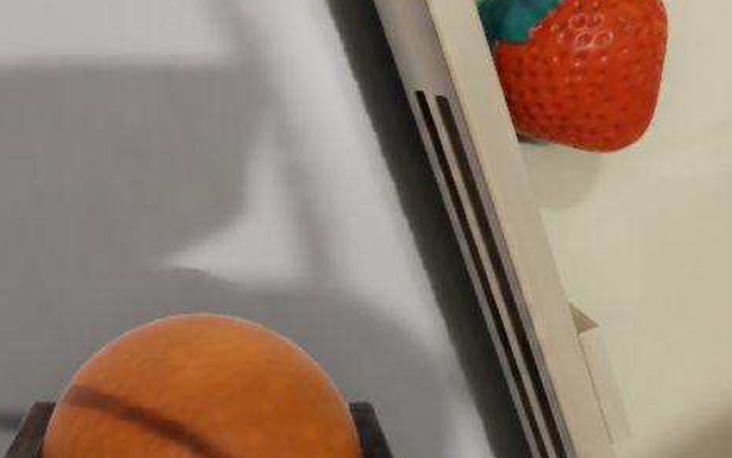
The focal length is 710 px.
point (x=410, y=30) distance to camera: 6.6 inches
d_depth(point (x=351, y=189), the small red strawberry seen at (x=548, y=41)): 1.7 inches
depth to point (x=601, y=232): 8.6 inches
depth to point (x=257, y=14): 7.6 inches
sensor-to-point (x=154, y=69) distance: 7.5 inches
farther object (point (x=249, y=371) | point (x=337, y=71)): point (x=337, y=71)
